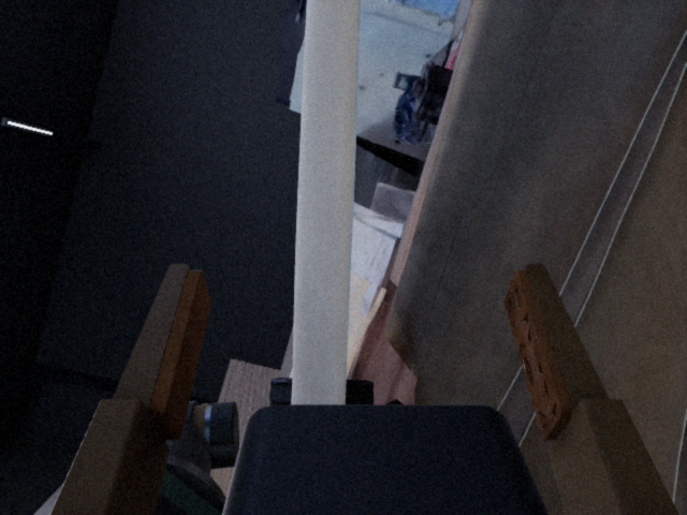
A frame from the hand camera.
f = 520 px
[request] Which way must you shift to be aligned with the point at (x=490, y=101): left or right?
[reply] Right
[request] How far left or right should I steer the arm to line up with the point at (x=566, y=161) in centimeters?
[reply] Right 11.8 cm
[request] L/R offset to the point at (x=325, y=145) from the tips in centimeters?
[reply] Left 0.9 cm
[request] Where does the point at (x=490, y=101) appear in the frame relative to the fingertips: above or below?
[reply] Above
